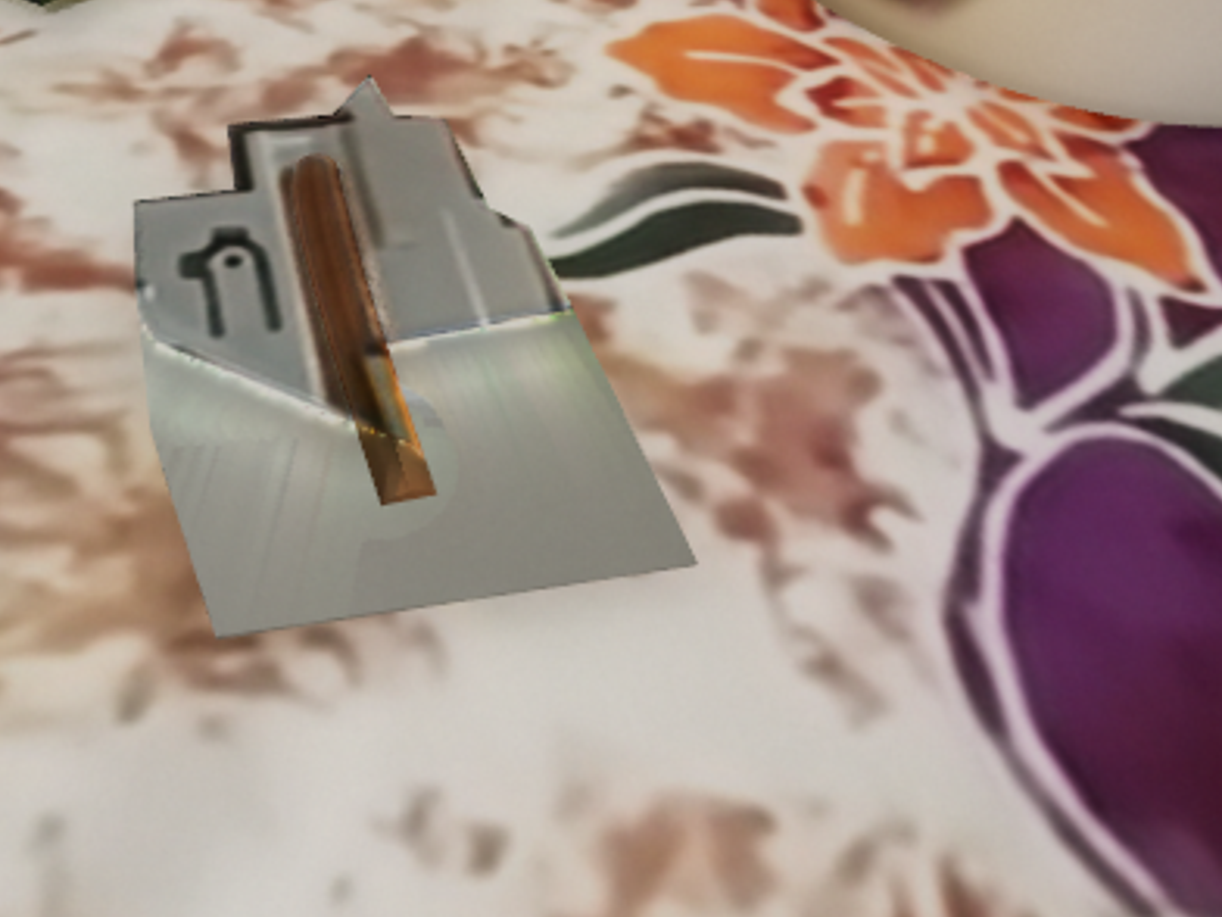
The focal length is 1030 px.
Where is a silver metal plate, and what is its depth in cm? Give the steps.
Position in the image: (313, 441)
Edges: (152, 440), (573, 307)
Apparent span = sqrt((573 - 152)^2 + (440 - 307)^2) = 442 px
Actual span ≈ 5.4 cm
Depth = focal length * actual span / apparent span = 1030 * 5.4 / 442 = 12.6 cm
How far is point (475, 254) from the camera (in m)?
0.137
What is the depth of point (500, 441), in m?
0.118
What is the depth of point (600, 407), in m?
0.123
